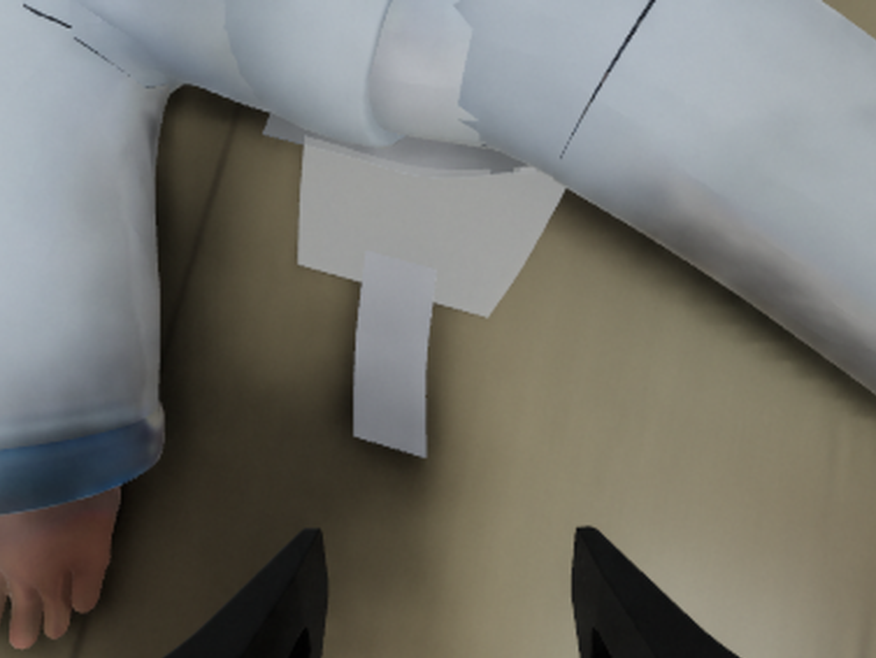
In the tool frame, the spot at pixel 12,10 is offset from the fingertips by 90 millimetres left, 82 millimetres up and 66 millimetres forward.
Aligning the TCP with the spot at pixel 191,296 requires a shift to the left.
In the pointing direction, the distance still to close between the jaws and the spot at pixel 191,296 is 99 millimetres.
